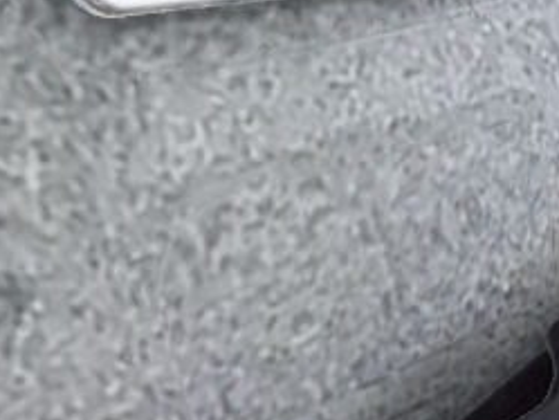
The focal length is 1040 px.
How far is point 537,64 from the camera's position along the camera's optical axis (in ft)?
1.080

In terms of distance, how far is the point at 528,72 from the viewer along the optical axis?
32.7cm

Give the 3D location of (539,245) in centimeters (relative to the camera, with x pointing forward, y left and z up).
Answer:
(33.9, -8.7, -1.2)

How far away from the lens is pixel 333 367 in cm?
29.4

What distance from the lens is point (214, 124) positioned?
0.264 m

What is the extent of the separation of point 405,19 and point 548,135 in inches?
2.87

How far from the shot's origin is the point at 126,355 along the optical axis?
257 mm

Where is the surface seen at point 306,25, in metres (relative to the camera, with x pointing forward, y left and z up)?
(0.276, -0.007, 0.049)

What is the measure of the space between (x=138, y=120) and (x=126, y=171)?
13 mm

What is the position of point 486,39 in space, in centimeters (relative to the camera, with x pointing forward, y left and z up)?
(31.5, -6.3, 5.2)

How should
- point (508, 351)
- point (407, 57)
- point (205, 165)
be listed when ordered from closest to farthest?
point (205, 165)
point (407, 57)
point (508, 351)

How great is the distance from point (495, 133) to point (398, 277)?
0.187 feet

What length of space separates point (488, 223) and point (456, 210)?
15 millimetres

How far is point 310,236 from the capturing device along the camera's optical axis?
0.285 metres

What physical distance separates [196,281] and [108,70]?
0.057 m

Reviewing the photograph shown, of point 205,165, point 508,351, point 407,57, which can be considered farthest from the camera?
point 508,351

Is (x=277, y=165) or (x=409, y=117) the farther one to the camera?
(x=409, y=117)

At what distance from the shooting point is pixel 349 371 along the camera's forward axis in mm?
297

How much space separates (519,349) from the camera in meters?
0.339

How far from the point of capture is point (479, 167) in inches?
12.56

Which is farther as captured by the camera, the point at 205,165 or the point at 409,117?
the point at 409,117
